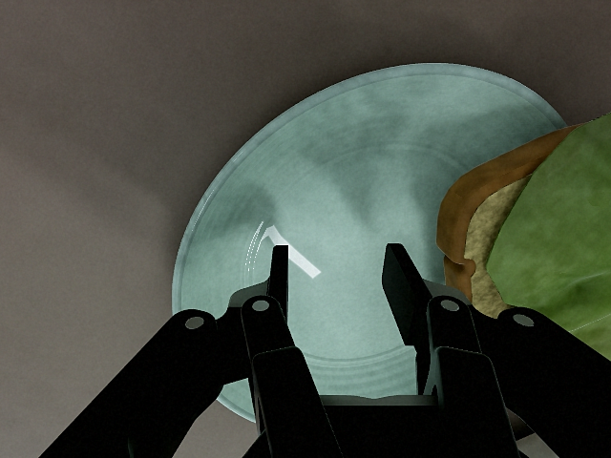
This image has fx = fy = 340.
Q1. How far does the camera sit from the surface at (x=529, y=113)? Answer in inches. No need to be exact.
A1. That's 5 in.

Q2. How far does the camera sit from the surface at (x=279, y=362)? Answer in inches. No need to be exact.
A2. That's 3 in.

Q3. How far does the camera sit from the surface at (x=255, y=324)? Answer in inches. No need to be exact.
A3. That's 4 in.

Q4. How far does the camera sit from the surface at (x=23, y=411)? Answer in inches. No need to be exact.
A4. That's 7 in.

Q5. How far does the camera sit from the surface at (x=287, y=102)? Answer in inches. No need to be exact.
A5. That's 5 in.

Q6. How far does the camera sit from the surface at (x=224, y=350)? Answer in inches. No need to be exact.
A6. That's 4 in.

